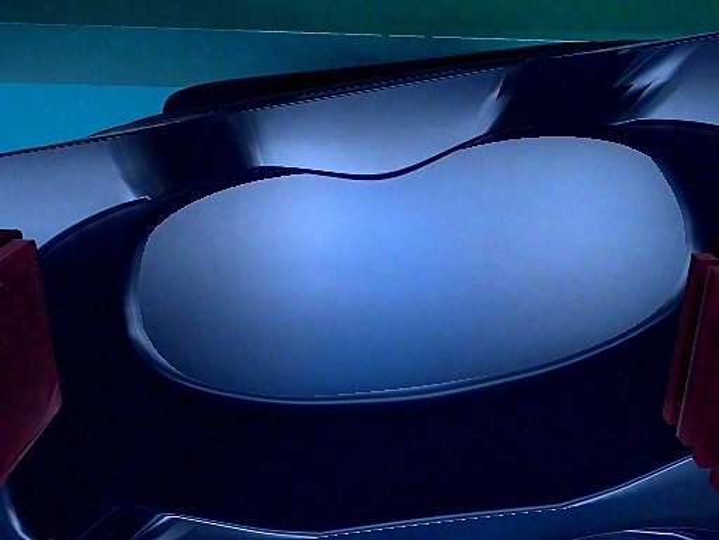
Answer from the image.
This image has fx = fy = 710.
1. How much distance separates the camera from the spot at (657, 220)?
I'd estimate 19.7 centimeters.
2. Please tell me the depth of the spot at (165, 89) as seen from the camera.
44.7 centimeters, roughly.
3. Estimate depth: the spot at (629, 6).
Roughly 42.3 centimeters from the viewpoint.
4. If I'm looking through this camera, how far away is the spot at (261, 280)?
The depth is 20.6 centimeters.
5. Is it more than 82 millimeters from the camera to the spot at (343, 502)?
yep
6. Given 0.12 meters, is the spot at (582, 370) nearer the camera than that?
nope
